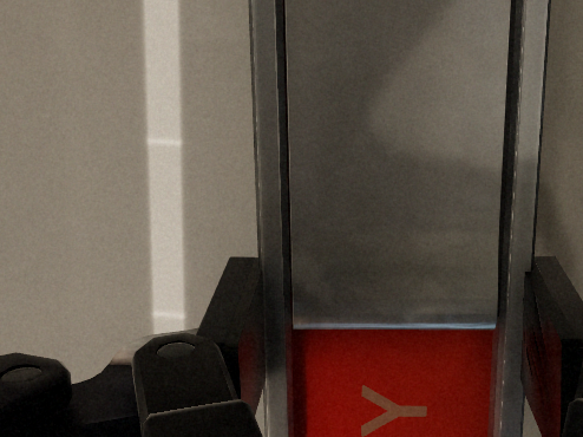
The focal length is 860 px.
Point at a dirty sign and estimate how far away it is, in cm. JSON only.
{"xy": [447, 6], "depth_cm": 13.9}
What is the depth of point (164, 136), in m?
0.227
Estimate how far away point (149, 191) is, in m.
0.232
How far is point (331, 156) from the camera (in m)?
0.147
